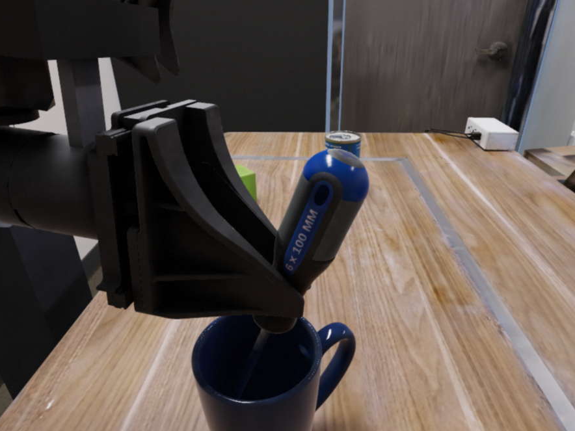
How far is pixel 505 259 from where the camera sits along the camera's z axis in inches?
20.48

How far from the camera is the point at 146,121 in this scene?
17.0 cm

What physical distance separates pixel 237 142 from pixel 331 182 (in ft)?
2.85

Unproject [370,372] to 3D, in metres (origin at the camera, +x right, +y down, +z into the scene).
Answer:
(0.078, 0.147, 0.364)

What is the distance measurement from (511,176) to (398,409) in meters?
0.62

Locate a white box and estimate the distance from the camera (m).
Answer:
[490,127], 0.920 m

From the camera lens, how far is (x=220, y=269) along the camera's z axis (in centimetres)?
20.4

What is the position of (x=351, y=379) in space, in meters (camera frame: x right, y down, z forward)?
(0.059, 0.151, 0.358)

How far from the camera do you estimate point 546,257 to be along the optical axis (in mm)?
522

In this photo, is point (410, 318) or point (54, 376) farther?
point (410, 318)

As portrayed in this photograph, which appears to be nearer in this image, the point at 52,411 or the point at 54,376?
the point at 52,411

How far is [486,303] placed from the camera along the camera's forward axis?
44.5 cm

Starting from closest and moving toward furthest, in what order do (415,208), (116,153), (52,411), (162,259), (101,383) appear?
1. (116,153)
2. (162,259)
3. (52,411)
4. (101,383)
5. (415,208)

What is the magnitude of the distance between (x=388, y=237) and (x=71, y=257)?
0.63 metres

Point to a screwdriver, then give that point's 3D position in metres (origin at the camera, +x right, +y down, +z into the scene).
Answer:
(297,250), at (0.005, 0.017, 0.193)

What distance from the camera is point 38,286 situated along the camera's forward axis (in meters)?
0.70

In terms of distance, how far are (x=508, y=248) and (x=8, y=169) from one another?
1.883ft

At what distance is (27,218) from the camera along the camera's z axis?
0.21 m

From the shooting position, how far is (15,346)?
76.1cm
